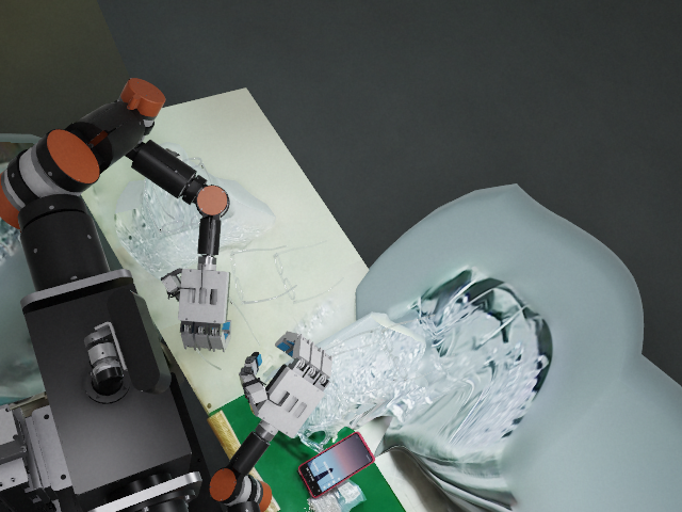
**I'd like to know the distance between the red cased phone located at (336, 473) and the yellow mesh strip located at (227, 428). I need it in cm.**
27

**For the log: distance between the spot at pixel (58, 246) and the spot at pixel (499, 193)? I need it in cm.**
120

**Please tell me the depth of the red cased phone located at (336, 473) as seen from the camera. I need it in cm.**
176

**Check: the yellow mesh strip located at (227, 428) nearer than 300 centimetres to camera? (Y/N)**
Y

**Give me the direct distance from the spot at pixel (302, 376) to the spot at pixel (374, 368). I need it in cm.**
35

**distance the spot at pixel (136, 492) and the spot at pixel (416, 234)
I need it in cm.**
109

